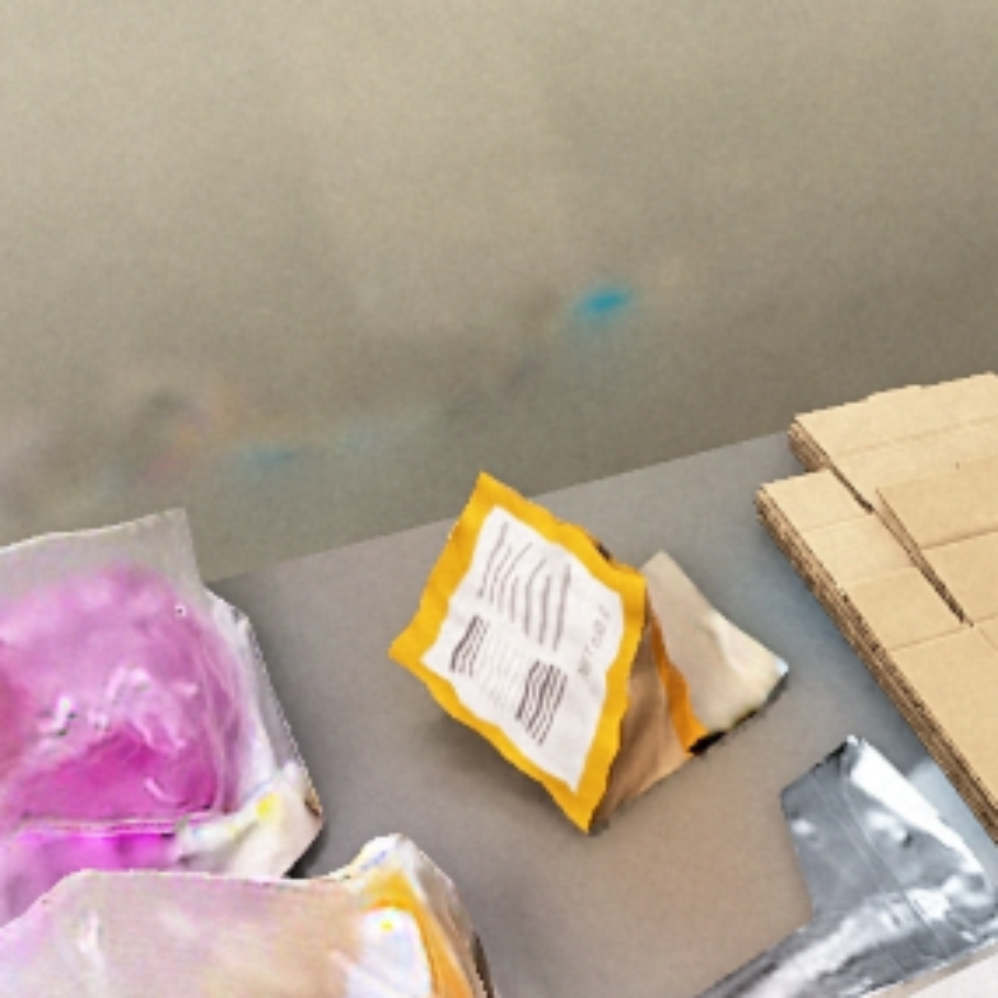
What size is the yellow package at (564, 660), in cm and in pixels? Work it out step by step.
Physical size ≈ 12.1 cm
Opposite edges: (441, 553), (682, 762)
Size in pixels = √((682 − 441)² + (762 − 553)²) = 319 px
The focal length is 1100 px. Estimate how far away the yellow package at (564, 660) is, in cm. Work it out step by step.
Depth = focal length × physical size ÷ size in pixels = 1100 × 12.1 ÷ 319 = 41.7 cm
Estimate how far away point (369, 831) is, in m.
0.395
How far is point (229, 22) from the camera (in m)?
0.661
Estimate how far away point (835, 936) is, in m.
0.360
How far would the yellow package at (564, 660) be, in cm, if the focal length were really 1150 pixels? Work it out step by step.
Depth = focal length × physical size ÷ size in pixels = 1150 × 12.1 ÷ 319 = 43.6 cm
